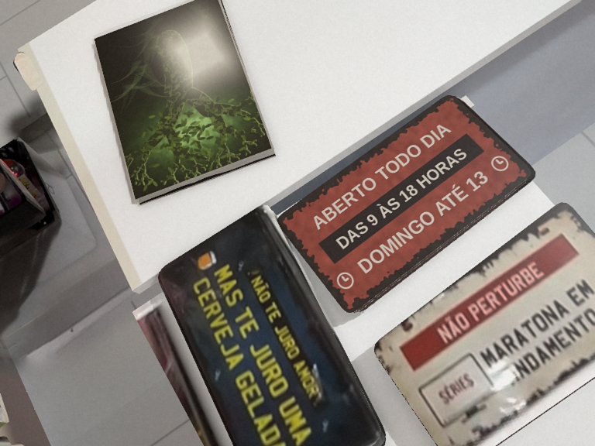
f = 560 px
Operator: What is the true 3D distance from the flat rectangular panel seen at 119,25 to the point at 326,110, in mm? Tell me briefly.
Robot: About 365 millimetres, straight-line.
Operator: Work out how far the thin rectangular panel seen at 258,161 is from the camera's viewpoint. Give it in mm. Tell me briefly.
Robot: Maybe 781 millimetres.
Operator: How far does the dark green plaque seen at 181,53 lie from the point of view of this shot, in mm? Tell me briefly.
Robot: Somewhere near 845 millimetres.
